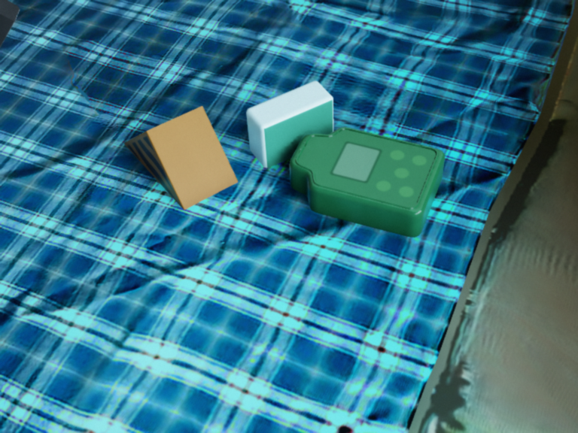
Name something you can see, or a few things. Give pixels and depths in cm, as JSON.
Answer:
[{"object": "green case", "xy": [375, 163], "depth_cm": 41.1}, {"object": "orange triangle block", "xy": [193, 160], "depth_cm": 41.8}]

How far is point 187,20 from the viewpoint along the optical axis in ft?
1.671

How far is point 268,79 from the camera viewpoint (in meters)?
0.473

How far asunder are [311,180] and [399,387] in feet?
0.329

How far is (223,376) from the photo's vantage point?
359mm

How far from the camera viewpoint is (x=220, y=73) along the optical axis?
47.8cm

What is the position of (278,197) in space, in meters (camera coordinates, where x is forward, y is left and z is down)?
(0.420, 0.005, -0.009)

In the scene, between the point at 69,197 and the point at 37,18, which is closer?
the point at 69,197

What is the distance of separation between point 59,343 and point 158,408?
51mm

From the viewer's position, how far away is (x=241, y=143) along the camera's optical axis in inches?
17.41

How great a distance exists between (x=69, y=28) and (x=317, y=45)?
134mm

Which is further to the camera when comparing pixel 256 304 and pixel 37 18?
pixel 37 18

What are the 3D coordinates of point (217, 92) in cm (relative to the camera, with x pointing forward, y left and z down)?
(46.8, 3.5, -6.2)

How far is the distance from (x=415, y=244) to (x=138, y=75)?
174 millimetres

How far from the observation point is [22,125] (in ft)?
1.500

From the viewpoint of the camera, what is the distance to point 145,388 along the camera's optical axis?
35.5cm

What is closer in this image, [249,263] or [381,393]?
[381,393]

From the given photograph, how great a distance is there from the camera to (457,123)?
446 millimetres
